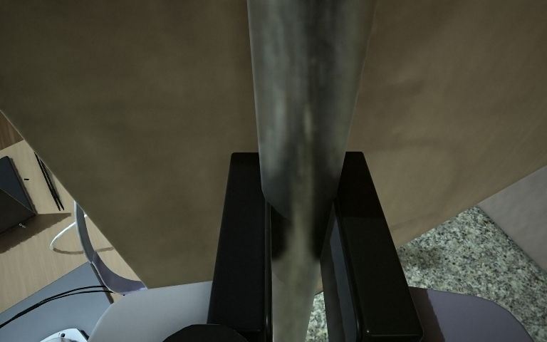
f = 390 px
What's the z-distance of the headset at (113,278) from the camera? ~26.4 inches
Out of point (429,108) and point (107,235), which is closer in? point (107,235)
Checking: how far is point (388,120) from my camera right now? ~4.9 inches
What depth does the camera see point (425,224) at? ~9.8 inches
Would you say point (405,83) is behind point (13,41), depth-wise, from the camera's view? yes
